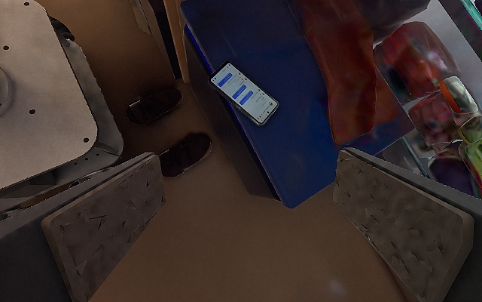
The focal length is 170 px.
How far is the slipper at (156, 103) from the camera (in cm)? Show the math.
Actual size ≈ 24.7 cm
Edges: (128, 118), (180, 92)
Apparent size = sqrt((180 - 128)^2 + (118 - 92)^2) = 58 px
Depth = focal length * actual size / apparent size = 170 * 24.7 / 58 = 72.4 cm
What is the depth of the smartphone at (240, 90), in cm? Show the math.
Actual size ≈ 17.0 cm
Edges: (216, 69), (270, 116)
Apparent size = sqrt((270 - 216)^2 + (116 - 69)^2) = 72 px
Depth = focal length * actual size / apparent size = 170 * 17.0 / 72 = 40.1 cm
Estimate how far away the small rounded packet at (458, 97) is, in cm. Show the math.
Actual size ≈ 10.7 cm
Edges: (446, 78), (468, 113)
Apparent size = sqrt((468 - 446)^2 + (113 - 78)^2) = 41 px
Depth = focal length * actual size / apparent size = 170 * 10.7 / 41 = 44.4 cm
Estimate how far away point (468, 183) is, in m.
0.50
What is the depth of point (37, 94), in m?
0.43
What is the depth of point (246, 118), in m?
0.41
